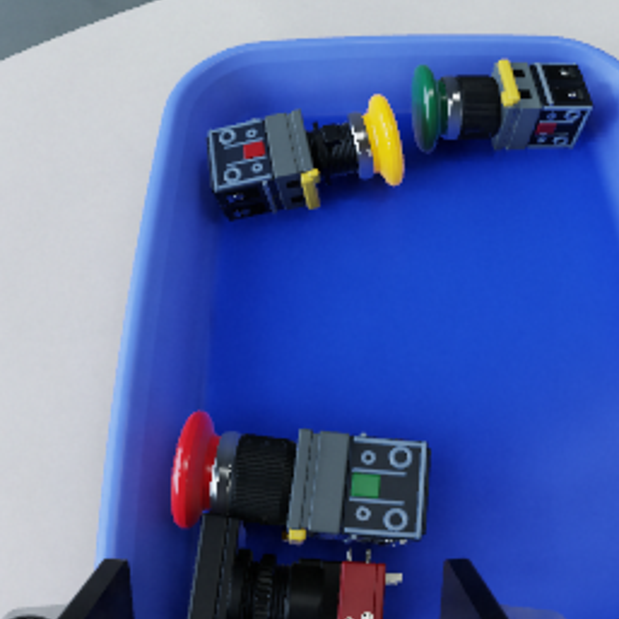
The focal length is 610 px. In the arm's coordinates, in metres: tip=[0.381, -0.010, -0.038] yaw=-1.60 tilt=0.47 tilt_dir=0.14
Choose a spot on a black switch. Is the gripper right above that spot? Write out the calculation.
Black switch: pixel (338, 588)
Going straight down, the gripper lands at: (295, 584)
Gap right in the picture ~ 0.013 m
Gap up in the picture ~ -0.002 m
Picture right, in the arm's axes = (cos(yaw), sin(yaw)) = (cos(-1.60), sin(-1.60)) = (-0.029, -1.000)
Picture up, in the arm's axes = (-sin(yaw), cos(yaw)) = (1.000, -0.029)
Move = gap right * picture right + gap up * picture up = 0.013 * (-0.029, -1.000) + (-0.002) * (1.000, -0.029) = (-0.002, -0.013) m
New position = tip + move = (0.381, -0.010) + (-0.002, -0.013) = (0.379, -0.023) m
Length of the move = sqrt((-0.002)**2 + (-0.013)**2) = 0.013 m
Lined up (within 0.02 m)? 0.013 < 0.02, so yes
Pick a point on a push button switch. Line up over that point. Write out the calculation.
Push button switch: pixel (261, 184)
Going straight down, the gripper lands at: (295, 584)
Gap right in the picture ~ -0.014 m
Gap up in the picture ~ 0.147 m
Picture right, in the arm's axes = (cos(yaw), sin(yaw)) = (cos(-1.60), sin(-1.60)) = (-0.029, -1.000)
Picture up, in the arm's axes = (-sin(yaw), cos(yaw)) = (1.000, -0.029)
Move = gap right * picture right + gap up * picture up = -0.014 * (-0.029, -1.000) + 0.147 * (1.000, -0.029) = (0.147, 0.010) m
New position = tip + move = (0.381, -0.010) + (0.147, 0.010) = (0.528, 0.000) m
Length of the move = sqrt(0.147**2 + 0.010**2) = 0.147 m
Lined up before moving (within 0.02 m)? 0.147 >= 0.02, so no
